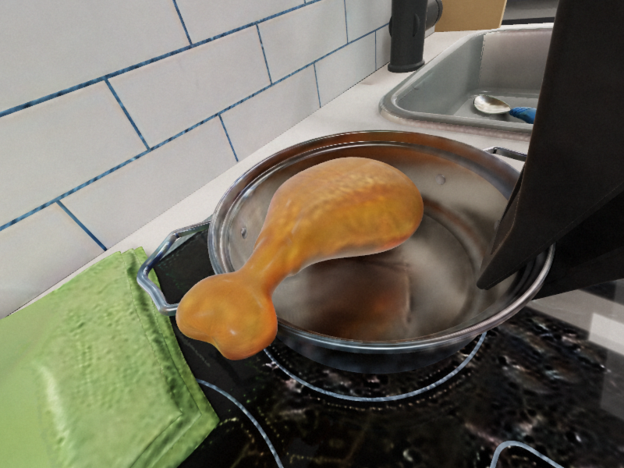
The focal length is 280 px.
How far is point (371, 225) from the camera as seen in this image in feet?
0.269

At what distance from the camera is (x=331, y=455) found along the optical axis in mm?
73

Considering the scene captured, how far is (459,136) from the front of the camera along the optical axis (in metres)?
0.180

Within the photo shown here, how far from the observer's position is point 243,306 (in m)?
0.052

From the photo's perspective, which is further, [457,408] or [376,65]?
[376,65]

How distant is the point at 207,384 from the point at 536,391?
9.4cm

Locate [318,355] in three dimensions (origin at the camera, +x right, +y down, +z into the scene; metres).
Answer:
(0.001, 0.032, 0.075)

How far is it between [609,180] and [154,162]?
0.597 ft

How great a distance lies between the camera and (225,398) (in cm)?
8.6

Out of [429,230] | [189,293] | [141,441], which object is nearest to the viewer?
[189,293]

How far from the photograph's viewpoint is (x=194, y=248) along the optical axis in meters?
0.139

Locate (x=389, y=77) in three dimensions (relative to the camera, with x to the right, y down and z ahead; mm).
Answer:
(76, -156, 280)

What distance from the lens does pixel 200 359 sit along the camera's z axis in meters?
0.097

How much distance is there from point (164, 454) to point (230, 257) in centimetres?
5.5

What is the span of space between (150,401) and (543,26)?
446 mm

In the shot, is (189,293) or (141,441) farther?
(141,441)

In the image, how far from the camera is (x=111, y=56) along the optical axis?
12.9 centimetres
